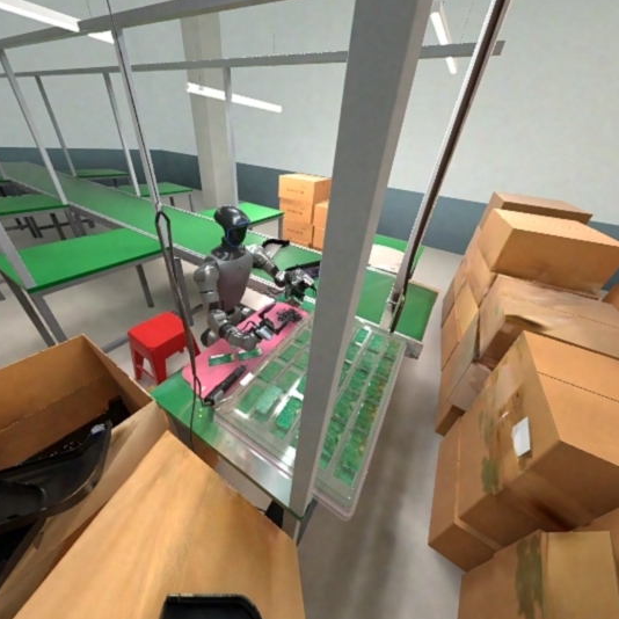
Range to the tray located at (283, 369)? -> It's 34.8 inches away.
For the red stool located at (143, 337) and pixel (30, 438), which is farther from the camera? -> the red stool located at (143, 337)
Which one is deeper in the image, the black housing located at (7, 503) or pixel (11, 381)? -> My answer is pixel (11, 381).
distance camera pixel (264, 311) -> 35.1 inches, roughly.
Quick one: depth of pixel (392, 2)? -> That's 5.1 inches.
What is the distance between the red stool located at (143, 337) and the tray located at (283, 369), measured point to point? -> Roughly 42.6 inches in a straight line.
